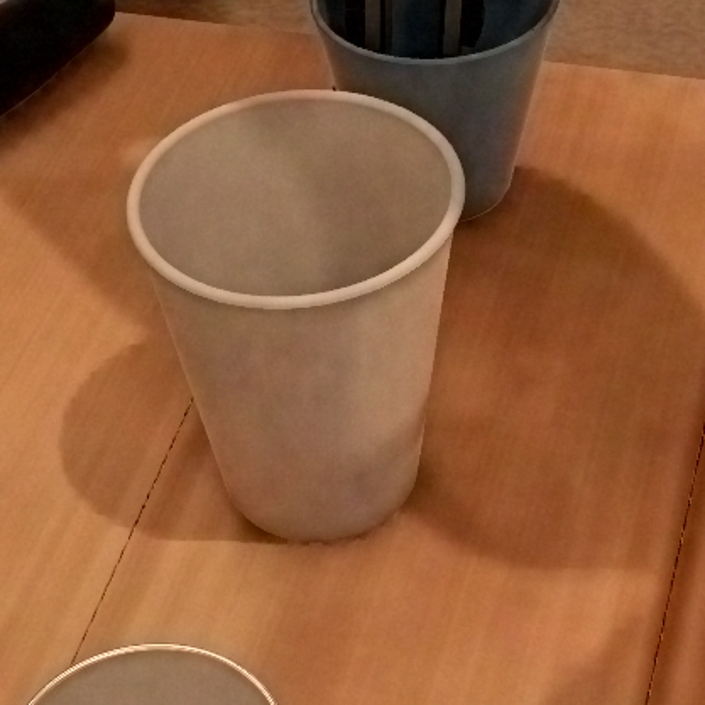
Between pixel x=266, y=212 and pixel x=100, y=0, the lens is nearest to pixel x=266, y=212.
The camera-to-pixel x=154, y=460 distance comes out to 24.3 inches.
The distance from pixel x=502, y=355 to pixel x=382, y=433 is 4.0 inches.
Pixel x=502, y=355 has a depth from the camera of 25.4 inches.
